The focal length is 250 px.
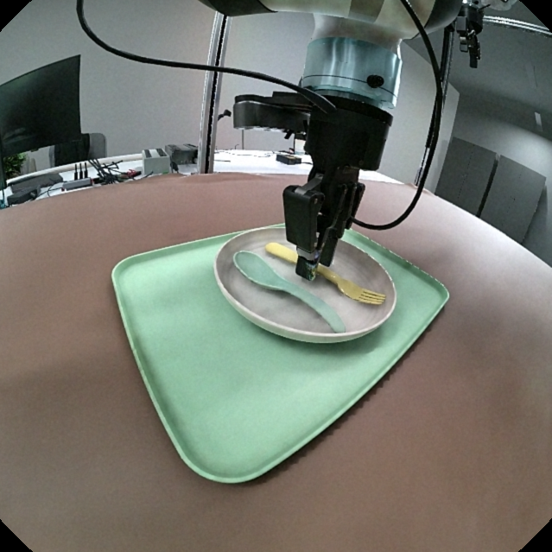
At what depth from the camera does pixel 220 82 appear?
51.4 centimetres

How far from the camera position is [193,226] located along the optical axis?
15.25 inches

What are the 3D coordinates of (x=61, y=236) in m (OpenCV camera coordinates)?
(-0.357, -0.066, 0.313)

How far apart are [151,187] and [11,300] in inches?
17.35

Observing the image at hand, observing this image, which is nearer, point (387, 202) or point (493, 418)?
point (493, 418)

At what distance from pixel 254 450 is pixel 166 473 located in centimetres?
5.8

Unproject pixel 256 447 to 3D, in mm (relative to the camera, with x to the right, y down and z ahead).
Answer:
(-12, 108, 134)

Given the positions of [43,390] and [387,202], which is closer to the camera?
[43,390]

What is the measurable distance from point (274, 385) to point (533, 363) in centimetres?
37.1

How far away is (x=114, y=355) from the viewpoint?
0.174 m

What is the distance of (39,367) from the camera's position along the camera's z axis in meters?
0.139

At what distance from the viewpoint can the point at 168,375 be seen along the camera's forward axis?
0.167 metres

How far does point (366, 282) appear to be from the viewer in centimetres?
29.5

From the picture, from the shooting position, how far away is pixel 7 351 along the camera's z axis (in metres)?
0.135

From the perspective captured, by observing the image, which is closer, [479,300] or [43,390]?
[43,390]

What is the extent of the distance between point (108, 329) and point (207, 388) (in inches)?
4.45

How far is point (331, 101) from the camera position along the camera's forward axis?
167 millimetres

